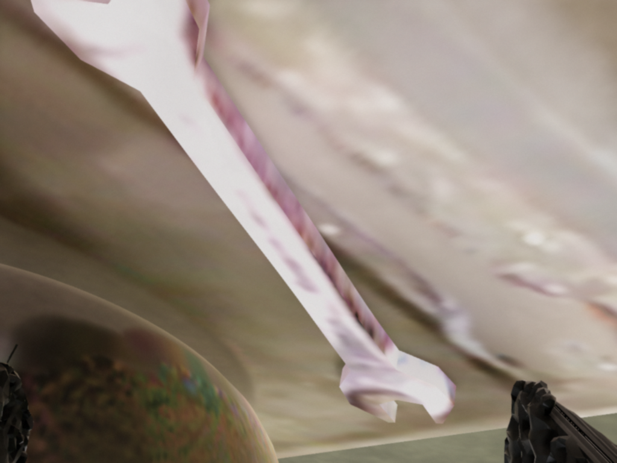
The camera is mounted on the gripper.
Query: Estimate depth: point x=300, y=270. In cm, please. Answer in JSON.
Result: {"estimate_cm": 15.8}
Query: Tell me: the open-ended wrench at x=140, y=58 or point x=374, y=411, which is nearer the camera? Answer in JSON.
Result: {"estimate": "open-ended wrench at x=140, y=58"}
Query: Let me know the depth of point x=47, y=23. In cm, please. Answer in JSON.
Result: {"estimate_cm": 11.2}
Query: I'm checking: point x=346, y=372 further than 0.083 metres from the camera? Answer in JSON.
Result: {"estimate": true}
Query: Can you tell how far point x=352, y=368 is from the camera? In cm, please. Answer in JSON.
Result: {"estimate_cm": 19.4}
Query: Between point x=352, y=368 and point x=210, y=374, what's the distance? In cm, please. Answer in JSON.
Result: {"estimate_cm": 3.8}
